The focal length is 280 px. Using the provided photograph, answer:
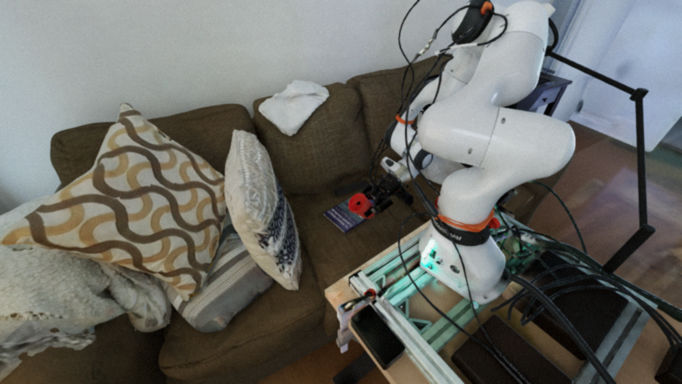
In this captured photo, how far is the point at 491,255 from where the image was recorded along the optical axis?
62.3 cm

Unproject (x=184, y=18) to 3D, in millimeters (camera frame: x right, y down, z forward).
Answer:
(-606, -671, 1083)

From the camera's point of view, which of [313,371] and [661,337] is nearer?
[661,337]

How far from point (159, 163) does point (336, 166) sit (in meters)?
0.731

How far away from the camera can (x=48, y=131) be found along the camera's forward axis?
1.068 meters

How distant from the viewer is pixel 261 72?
4.397ft

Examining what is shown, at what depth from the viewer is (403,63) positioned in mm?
1736

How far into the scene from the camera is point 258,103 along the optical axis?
1274 mm

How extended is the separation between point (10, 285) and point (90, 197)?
287mm

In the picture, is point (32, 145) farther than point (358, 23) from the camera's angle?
No

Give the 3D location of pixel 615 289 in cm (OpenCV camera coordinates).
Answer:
(60.9, 21.5, 62.2)

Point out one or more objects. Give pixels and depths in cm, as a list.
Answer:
- cream tasselled pillow (246,207): 69.9 cm
- red cup (364,205): 97.6 cm
- wavy patterned pillow (133,208): 71.2 cm
- white cloth (287,110): 122.5 cm

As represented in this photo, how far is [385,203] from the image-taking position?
96.9 centimetres

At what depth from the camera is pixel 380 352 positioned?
21.83 inches

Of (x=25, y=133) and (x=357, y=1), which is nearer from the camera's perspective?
(x=25, y=133)

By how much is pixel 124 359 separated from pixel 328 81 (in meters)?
1.418

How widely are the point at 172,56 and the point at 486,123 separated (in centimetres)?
121.5

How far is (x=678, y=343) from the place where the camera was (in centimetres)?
54.8
